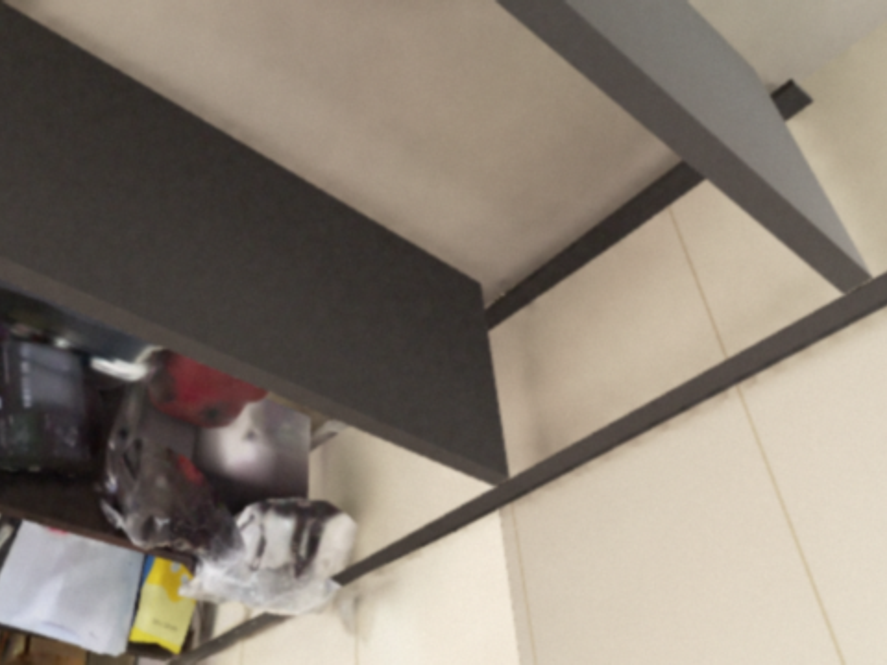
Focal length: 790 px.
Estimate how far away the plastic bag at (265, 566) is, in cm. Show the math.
Physical span: about 14.6 cm
Opposite edges: (259, 609), (277, 499)
Span in the image = sqrt((277 - 259)^2 + (609 - 499)^2) = 111 px
Distance = focal length * physical span / span in the image = 790 * 14.6 / 111 = 103.9 cm
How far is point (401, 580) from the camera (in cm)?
108.5
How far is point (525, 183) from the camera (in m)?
0.995
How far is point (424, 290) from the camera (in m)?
0.971
